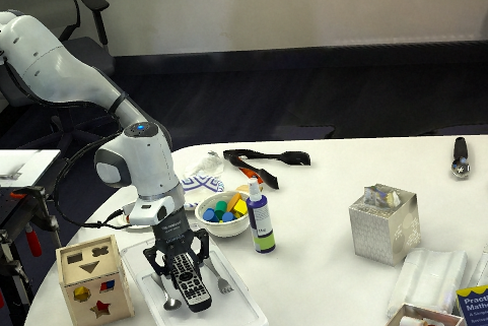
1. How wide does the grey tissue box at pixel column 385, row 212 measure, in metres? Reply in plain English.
About 0.15 metres.
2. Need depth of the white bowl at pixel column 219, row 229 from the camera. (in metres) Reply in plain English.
Estimated at 2.49 metres.
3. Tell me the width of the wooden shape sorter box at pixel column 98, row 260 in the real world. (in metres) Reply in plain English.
Best guess: 0.14 metres.
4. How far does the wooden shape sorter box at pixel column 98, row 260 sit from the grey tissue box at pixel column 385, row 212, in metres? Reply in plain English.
Around 0.65 metres.
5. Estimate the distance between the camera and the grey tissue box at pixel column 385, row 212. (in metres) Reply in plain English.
Roughly 2.24 metres.
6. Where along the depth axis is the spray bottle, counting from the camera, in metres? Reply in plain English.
The camera is 2.36 metres from the spray bottle.
